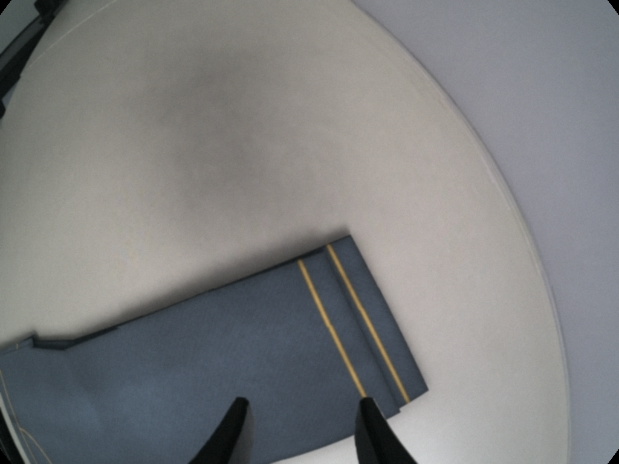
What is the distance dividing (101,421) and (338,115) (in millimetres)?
316

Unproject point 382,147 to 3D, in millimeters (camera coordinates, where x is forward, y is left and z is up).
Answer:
(182, -54, 63)

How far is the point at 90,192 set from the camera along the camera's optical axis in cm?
17.6

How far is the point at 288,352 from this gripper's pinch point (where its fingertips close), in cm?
5.0

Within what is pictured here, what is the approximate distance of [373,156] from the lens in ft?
0.591

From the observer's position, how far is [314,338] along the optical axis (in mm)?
142

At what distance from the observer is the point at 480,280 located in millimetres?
158

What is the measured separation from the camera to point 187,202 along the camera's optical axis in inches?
6.78

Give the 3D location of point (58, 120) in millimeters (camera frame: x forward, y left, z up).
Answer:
(204, 327, 145)

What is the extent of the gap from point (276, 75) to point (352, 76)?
0.220 feet

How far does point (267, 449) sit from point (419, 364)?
0.113m

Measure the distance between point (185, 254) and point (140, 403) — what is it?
0.381 feet

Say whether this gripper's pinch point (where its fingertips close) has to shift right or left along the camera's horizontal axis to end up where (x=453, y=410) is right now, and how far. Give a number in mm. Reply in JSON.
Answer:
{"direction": "right", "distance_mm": 104}

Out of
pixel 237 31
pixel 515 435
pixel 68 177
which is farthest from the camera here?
pixel 237 31

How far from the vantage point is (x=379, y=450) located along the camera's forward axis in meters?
0.060

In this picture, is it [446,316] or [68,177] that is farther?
[68,177]

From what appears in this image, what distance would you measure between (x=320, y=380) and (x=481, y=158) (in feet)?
0.689

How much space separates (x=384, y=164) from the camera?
0.586 feet

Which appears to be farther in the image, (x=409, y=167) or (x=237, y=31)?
(x=237, y=31)

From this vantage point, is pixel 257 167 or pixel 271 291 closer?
pixel 271 291

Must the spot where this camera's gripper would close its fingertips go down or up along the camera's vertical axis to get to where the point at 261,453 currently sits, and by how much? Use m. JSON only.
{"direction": "down", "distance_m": 0.066}

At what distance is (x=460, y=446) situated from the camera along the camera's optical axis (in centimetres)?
12.6

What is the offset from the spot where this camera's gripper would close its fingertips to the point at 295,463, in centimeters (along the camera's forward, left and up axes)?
(3.6, 0.8, -8.2)

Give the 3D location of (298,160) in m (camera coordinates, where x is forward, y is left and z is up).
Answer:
(0.179, 0.008, 0.051)

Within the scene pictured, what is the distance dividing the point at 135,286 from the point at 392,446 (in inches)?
7.21

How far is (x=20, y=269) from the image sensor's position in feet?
0.517

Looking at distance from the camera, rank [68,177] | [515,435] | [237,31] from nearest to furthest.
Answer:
[515,435]
[68,177]
[237,31]
